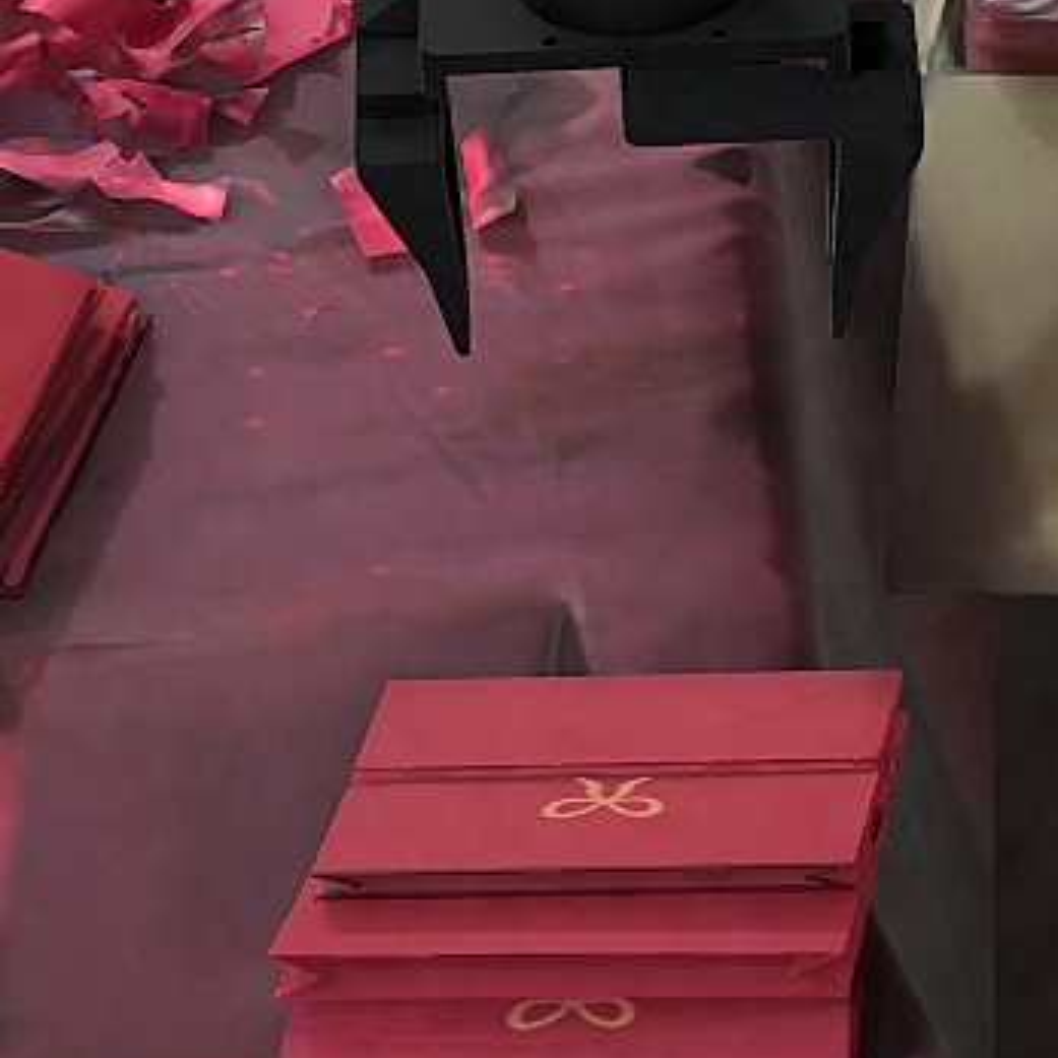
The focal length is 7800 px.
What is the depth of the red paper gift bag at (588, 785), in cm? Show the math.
True size ≈ 13.8 cm
Edge pixels: (348, 790), (881, 780)
Apparent size = sqrt((881 - 348)^2 + (790 - 780)^2) = 533 px
Distance from the camera = focal length * true size / apparent size = 7800 * 13.8 / 533 = 202.0 cm
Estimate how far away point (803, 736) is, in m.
2.025
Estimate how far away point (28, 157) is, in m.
2.317
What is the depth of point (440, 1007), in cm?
194.1
